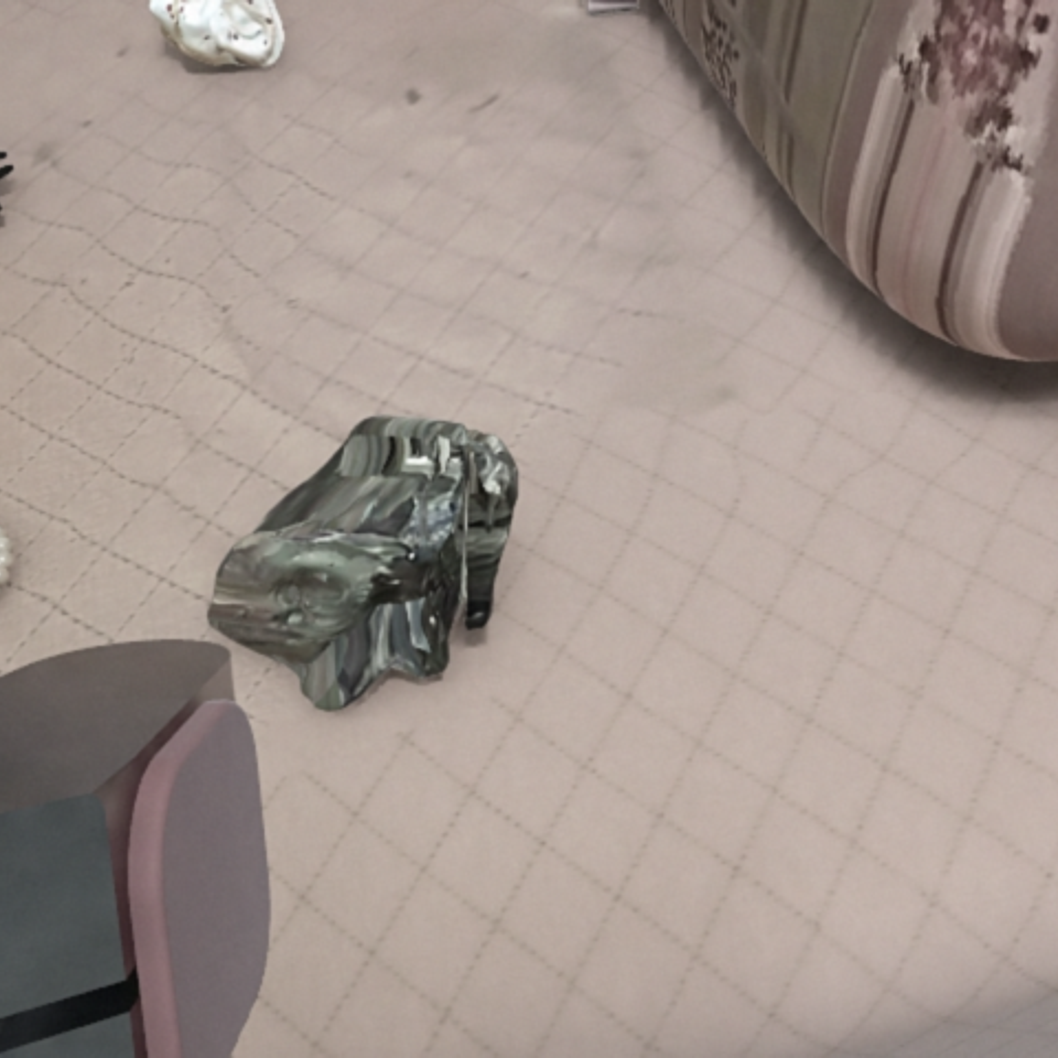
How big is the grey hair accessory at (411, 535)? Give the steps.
True size ≈ 12.8 cm
Edge pixels: (284, 663), (504, 443)
Size in pixels = sqrt((504 - 284)^2 + (663 - 443)^2) = 311 px
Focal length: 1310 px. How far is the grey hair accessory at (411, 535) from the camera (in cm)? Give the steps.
Distance from the camera = focal length * true size / size in pixels = 1310 * 12.8 / 311 = 53.9 cm
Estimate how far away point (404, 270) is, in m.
0.684
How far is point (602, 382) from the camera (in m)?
0.638
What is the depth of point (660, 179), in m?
0.728
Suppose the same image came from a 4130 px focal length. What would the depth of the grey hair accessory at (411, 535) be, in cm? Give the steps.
Distance from the camera = focal length * true size / size in pixels = 4130 * 12.8 / 311 = 170.0 cm
